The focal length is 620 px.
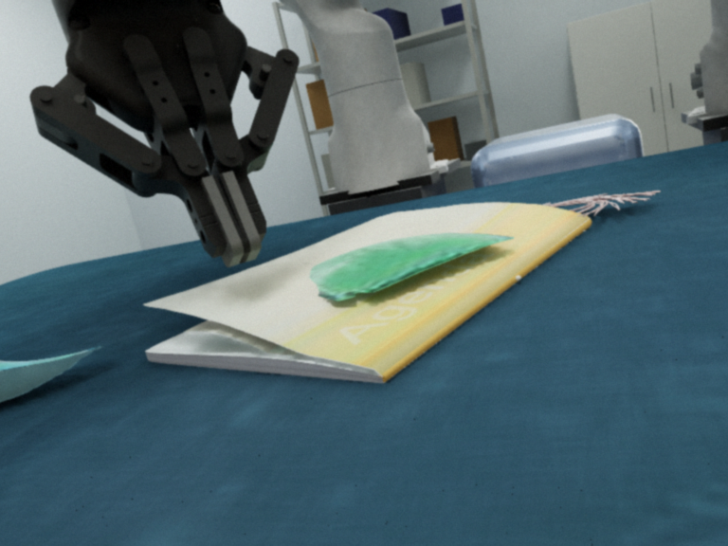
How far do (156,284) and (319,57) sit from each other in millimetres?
483

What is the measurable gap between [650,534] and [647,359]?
0.251ft

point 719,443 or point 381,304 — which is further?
point 381,304

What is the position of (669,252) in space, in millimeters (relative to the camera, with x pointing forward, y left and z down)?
(273, -136, -9)

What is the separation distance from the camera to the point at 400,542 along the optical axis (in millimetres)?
124

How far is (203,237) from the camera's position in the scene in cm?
27.9

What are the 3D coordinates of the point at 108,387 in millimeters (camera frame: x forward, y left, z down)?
(270, 111, 50)

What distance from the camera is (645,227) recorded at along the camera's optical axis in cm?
32.9

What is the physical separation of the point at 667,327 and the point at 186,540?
6.05 inches

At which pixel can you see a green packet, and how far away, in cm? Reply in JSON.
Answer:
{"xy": [357, 273], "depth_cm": 29.1}

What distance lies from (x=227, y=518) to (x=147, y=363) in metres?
0.162

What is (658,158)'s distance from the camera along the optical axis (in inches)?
22.35

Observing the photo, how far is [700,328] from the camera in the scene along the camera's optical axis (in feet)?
0.620

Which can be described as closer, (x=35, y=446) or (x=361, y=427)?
(x=361, y=427)

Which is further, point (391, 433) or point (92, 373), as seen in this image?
point (92, 373)

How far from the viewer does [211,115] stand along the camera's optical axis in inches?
11.00

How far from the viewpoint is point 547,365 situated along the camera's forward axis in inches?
7.42

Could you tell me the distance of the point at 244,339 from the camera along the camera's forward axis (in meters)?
0.249
